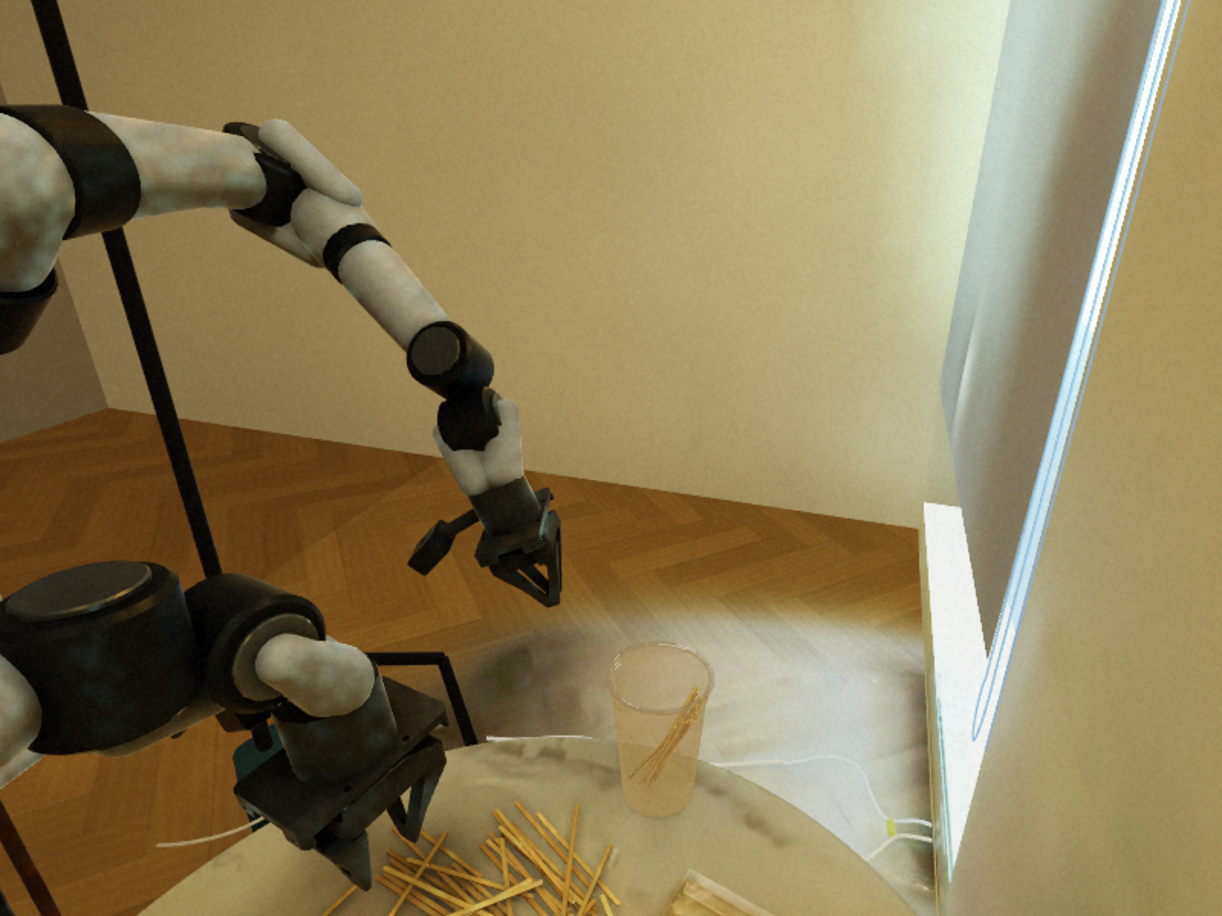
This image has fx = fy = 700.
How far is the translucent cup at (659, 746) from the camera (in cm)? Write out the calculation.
Physical span ≈ 17.8 cm
Edge pixels: (659, 640), (659, 816)
Span in the image = 816 − 640 = 176 px
Distance from the camera = focal length × physical span / span in the image = 700 × 17.8 / 176 = 70.8 cm
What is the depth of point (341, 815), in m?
0.376
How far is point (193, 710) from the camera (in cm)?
31.7
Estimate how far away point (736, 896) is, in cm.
65.3
